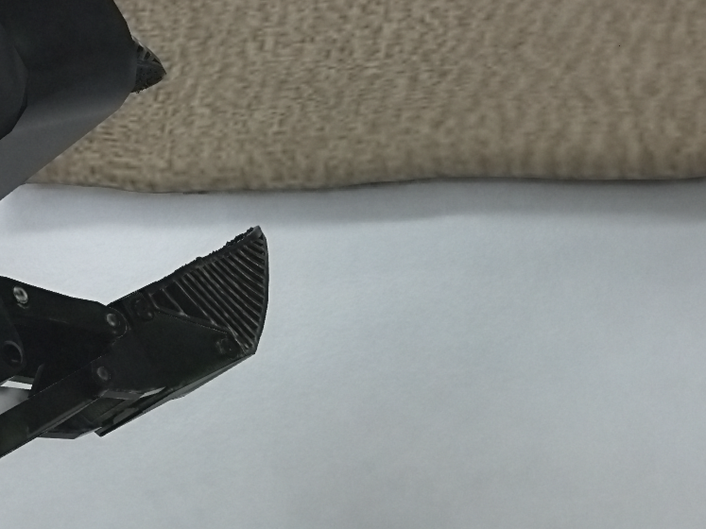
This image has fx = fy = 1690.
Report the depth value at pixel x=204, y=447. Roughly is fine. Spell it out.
fifty centimetres
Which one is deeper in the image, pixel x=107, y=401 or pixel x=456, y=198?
pixel x=456, y=198
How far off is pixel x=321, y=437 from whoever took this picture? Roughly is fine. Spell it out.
forty-nine centimetres
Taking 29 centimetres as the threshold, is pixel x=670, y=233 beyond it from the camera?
yes
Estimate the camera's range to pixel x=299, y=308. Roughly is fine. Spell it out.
fifty-two centimetres
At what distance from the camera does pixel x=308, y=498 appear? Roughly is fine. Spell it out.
forty-eight centimetres
